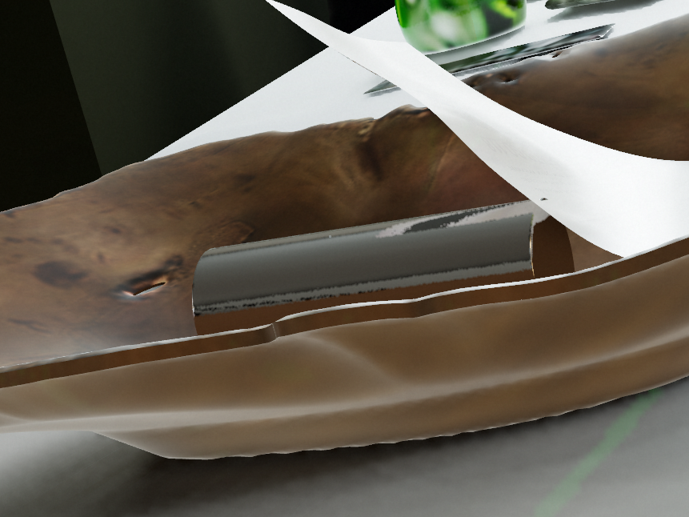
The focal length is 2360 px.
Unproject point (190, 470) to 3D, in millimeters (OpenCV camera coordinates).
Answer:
(-32, 45, 498)

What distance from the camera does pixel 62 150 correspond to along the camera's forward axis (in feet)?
6.774

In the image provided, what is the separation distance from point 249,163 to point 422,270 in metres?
0.136

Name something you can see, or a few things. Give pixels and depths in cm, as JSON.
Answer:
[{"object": "flat bar", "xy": [536, 50], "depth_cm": 101.9}, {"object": "green ball", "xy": [443, 10], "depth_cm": 112.1}, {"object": "white paper", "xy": [555, 168], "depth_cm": 52.8}]

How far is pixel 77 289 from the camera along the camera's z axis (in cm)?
56.3

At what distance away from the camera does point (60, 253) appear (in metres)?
0.580

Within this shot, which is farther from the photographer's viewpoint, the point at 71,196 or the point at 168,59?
the point at 168,59

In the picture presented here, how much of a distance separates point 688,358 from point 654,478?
50 mm

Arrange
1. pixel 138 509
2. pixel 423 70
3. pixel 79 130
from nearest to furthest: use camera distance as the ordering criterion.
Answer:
pixel 138 509 < pixel 423 70 < pixel 79 130

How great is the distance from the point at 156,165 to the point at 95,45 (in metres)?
1.483

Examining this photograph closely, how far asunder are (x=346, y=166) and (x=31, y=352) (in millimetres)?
104

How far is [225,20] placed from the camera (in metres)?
2.363

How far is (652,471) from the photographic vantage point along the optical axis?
1.340ft

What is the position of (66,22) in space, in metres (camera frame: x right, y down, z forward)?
(-0.241, -0.205, 2.052)

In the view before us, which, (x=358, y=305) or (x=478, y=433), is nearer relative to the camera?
(x=358, y=305)

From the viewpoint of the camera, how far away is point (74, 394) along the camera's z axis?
42.9 centimetres

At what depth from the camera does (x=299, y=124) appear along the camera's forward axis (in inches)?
40.09

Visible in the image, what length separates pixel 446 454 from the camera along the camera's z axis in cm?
45.5
